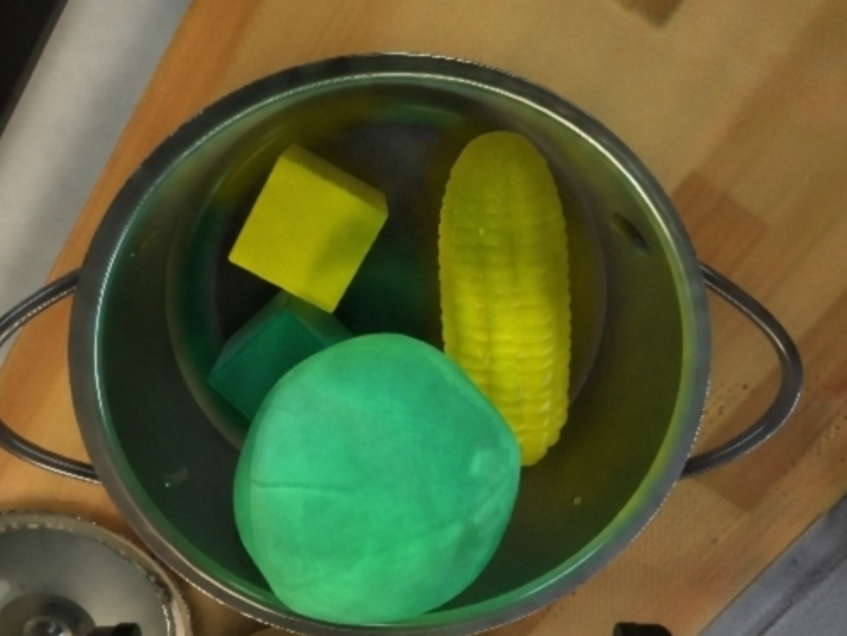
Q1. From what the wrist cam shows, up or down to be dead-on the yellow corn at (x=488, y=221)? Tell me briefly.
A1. That's a move up.

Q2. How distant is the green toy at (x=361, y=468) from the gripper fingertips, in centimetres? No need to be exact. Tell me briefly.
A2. 3 cm away.

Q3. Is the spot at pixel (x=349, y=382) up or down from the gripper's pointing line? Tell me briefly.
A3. Move up.

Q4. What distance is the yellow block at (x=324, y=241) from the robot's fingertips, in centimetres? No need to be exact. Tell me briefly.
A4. Close to 9 cm.

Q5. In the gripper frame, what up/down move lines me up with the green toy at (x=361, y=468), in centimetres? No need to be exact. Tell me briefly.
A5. Move the gripper 1 cm up.

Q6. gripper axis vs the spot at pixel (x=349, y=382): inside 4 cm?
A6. Yes.

